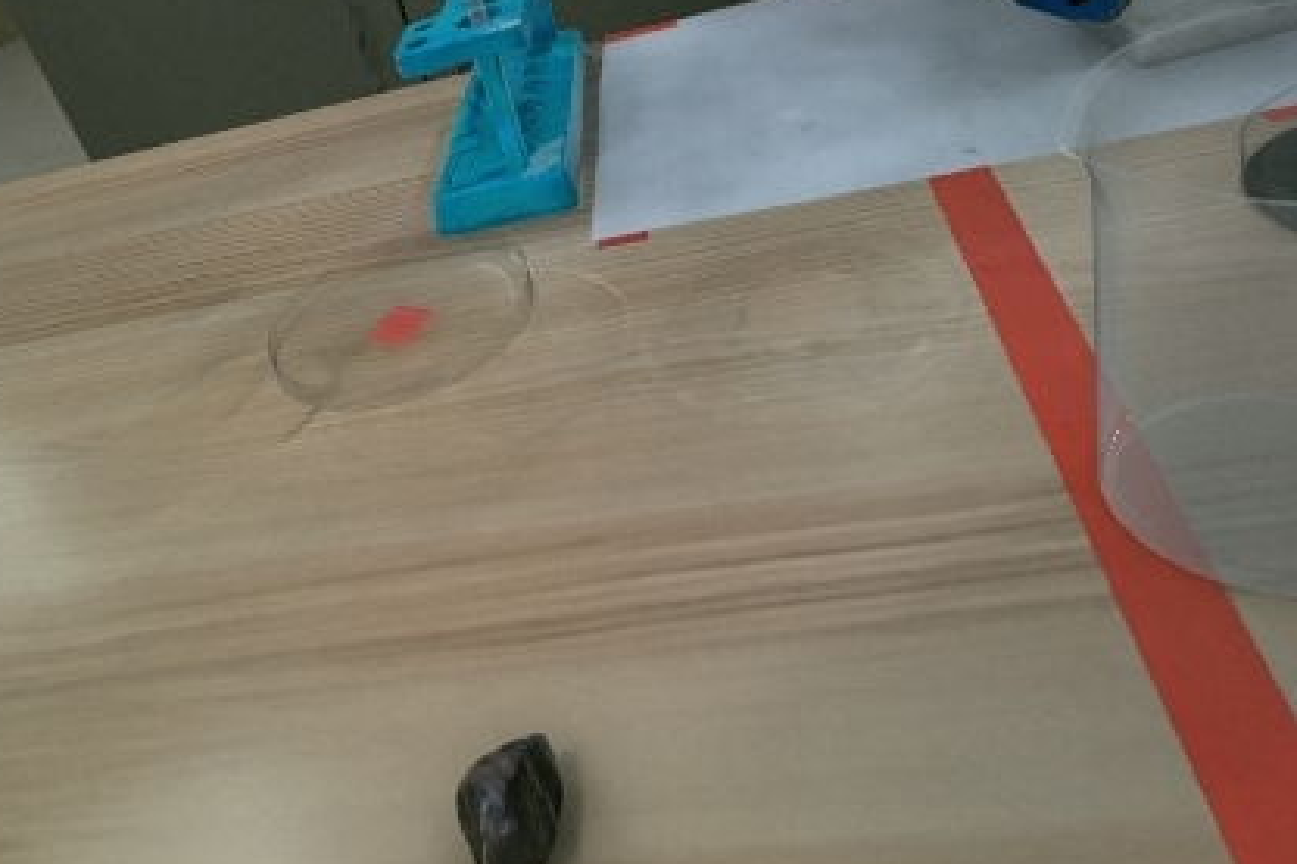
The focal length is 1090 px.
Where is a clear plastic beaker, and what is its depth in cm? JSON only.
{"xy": [1248, 285], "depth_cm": 17.9}
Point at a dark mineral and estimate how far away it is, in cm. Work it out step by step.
Position in the image: (525, 818)
Edge pixels: (468, 841), (560, 811)
Apparent size = √((560 − 468)² + (841 − 811)²) = 97 px
True size ≈ 1.9 cm
Depth = focal length × true size ÷ apparent size = 1090 × 1.9 ÷ 97 = 21.4 cm
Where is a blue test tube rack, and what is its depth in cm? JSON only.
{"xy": [491, 166], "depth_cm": 44.1}
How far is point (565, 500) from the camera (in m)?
0.30
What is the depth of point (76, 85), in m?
1.30
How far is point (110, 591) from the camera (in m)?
0.32
